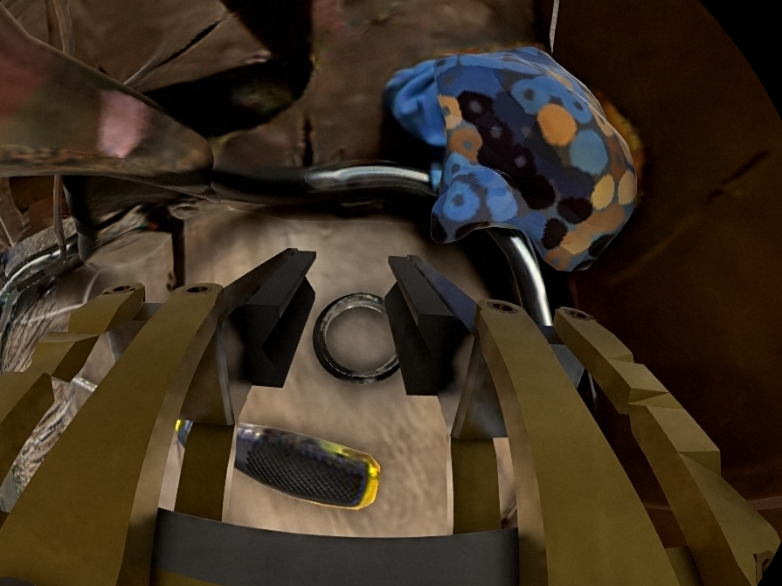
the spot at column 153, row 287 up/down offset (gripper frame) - 2.2 cm down
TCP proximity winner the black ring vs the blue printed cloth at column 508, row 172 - the black ring
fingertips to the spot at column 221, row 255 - 11.8 cm
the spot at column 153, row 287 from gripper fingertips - 16.5 cm
